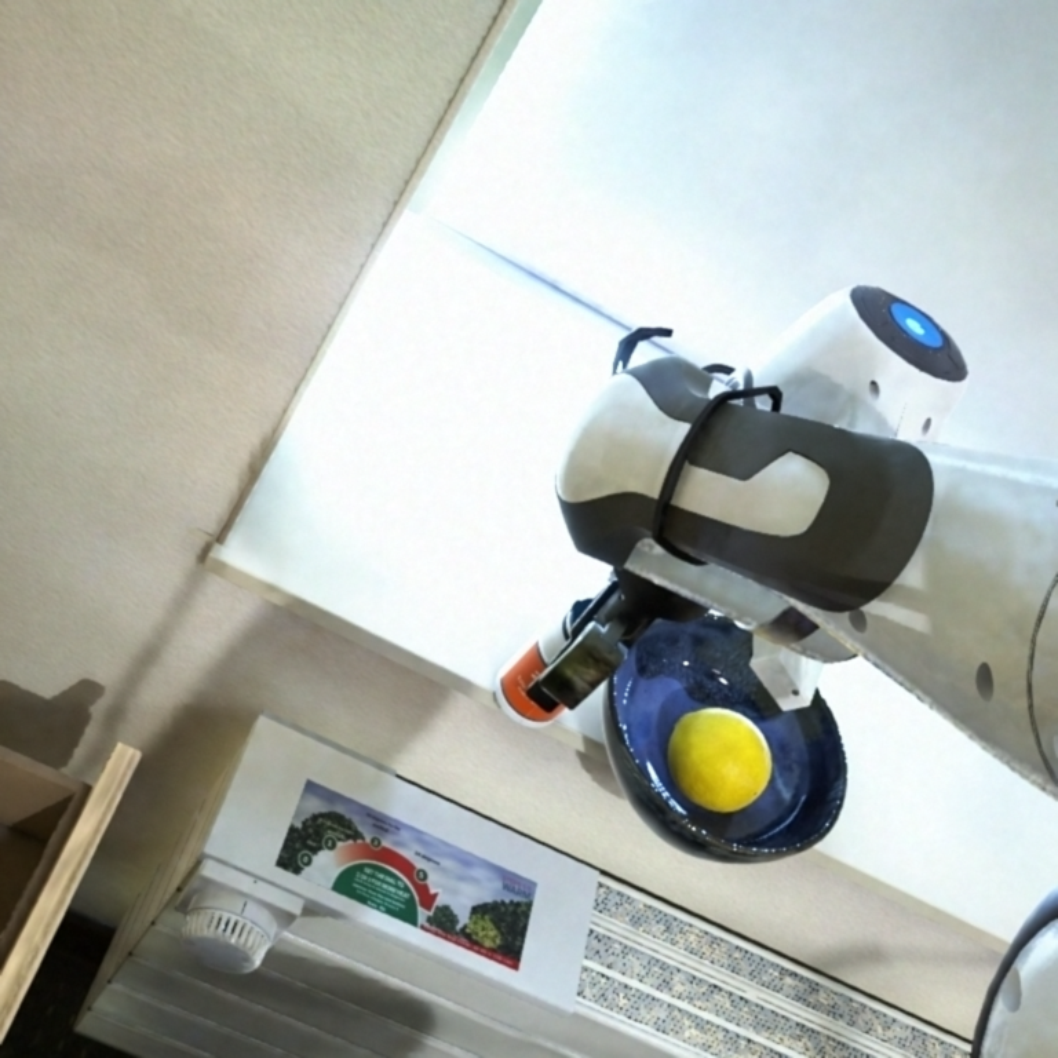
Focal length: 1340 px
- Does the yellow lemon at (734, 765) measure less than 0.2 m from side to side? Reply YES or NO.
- YES
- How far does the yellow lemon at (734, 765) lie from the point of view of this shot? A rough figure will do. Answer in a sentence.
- The yellow lemon at (734, 765) sits about 0.90 m away.
